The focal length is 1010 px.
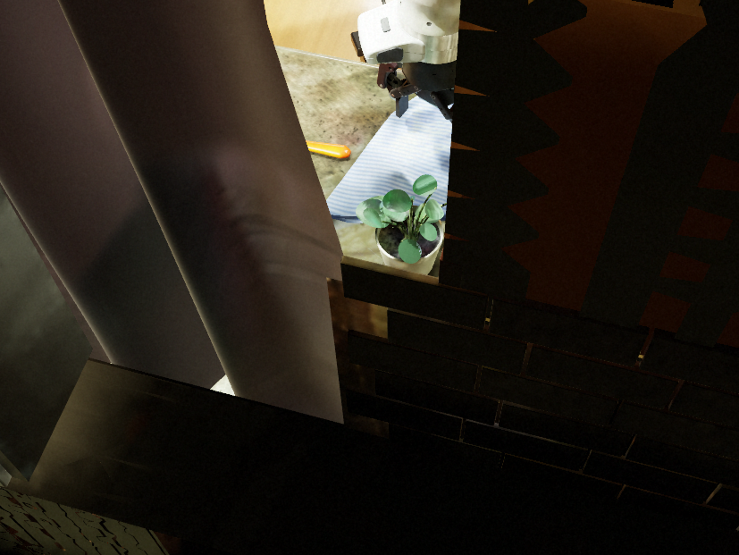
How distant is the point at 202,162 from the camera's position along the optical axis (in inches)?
26.59

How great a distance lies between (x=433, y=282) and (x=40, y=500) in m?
1.034

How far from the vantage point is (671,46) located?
0.770 meters

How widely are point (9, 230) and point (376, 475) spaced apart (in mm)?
358

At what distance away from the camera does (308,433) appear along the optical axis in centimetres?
88.5

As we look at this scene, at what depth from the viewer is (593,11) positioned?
2.594 feet

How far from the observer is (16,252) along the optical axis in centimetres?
74.3

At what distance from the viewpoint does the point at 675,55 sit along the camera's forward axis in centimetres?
42.1

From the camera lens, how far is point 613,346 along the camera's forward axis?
633mm

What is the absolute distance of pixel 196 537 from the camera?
33.09 inches

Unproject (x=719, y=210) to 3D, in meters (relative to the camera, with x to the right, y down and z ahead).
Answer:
(0.173, -0.033, 0.496)

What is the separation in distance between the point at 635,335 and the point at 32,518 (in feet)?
5.669

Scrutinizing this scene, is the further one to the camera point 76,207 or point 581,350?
point 76,207

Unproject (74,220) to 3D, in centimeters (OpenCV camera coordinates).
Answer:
(-22.6, -4.4, 78.1)

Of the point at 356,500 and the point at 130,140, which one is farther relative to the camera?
the point at 356,500

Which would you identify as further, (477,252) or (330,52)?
(330,52)

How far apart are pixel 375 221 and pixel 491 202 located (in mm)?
603
